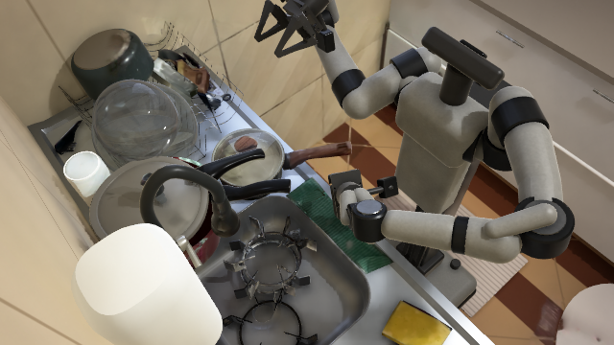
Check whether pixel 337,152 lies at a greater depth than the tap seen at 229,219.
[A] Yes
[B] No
A

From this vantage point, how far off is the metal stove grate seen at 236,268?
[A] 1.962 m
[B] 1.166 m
B

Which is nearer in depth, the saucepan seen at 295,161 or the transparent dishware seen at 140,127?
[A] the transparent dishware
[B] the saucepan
A

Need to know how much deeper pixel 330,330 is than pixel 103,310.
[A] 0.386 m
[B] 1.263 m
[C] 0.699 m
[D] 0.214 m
C

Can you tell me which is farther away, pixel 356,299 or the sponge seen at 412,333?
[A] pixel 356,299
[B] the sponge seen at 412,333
A

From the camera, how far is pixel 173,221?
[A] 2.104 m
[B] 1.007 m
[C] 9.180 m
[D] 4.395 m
B

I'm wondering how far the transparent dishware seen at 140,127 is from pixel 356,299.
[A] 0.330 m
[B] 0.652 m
B

